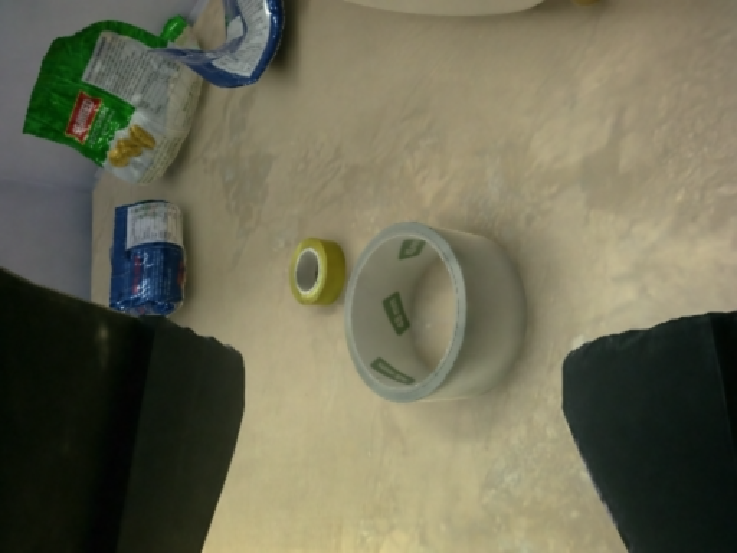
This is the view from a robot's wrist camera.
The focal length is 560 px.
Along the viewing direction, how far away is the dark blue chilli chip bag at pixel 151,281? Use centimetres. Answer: 57.9 cm
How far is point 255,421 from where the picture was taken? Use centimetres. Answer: 47.3 cm
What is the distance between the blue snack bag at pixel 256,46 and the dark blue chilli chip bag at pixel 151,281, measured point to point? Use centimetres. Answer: 25.9 cm
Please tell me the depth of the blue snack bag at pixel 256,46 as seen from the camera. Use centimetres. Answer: 48.7 cm
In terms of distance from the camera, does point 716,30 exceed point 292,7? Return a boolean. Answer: False
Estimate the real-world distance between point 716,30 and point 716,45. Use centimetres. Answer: 0.6 cm
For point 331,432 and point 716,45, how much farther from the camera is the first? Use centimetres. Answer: 17.0 cm
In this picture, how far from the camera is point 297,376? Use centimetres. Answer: 42.9 cm
